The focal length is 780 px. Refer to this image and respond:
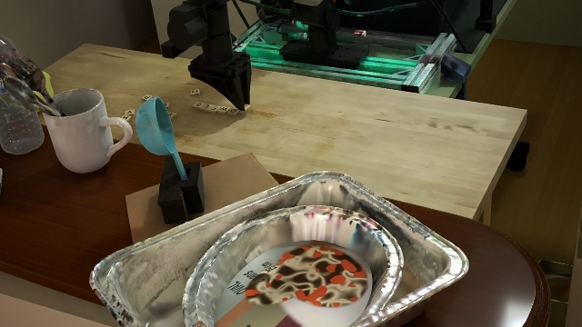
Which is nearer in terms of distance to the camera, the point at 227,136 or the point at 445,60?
the point at 227,136

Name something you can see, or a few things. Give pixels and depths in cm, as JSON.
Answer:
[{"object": "spoon", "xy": [30, 98], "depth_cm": 101.2}, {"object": "blue scoop", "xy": [148, 130], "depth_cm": 91.2}, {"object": "white mug", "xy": [87, 126], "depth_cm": 104.6}, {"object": "utensil", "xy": [35, 78], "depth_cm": 104.6}]

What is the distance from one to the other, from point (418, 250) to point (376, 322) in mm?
136

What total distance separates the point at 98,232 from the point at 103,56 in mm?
919

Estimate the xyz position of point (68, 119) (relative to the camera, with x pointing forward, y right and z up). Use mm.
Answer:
(1031, -295, 59)

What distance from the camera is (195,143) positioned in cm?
144.6

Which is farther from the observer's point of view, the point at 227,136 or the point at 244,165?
the point at 227,136

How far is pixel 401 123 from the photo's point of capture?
1433 mm

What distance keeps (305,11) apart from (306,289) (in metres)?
0.970

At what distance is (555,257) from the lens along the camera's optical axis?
8.049 ft

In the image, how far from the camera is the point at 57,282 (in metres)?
0.934

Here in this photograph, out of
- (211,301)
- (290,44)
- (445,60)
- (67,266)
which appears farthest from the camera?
(290,44)

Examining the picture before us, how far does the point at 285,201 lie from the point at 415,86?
772 mm

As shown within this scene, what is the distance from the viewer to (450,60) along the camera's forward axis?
1664 mm

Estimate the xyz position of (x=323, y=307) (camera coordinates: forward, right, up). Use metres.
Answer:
(0.792, 0.033, -0.147)

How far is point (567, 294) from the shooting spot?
1.805 metres

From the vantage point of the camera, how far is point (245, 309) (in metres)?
0.801

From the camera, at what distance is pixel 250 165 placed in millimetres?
1070
